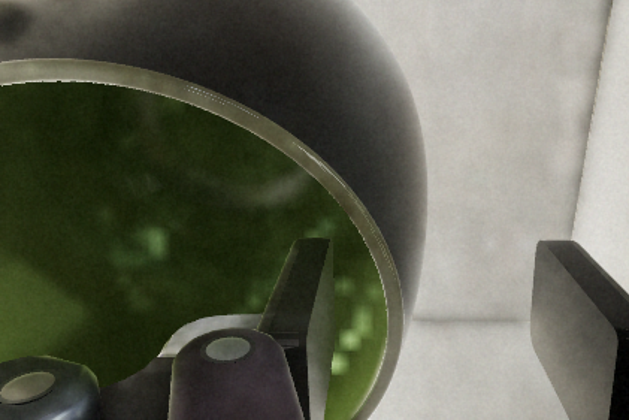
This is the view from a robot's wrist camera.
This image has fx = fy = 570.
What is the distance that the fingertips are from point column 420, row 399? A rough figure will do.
around 28 centimeters
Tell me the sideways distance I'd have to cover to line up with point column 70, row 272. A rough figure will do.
left by 9 centimeters
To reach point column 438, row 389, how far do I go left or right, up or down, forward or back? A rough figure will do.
right by 3 centimeters, down by 18 centimeters, forward by 22 centimeters
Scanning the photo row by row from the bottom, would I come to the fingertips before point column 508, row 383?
no
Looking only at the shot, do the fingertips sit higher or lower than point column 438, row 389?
higher
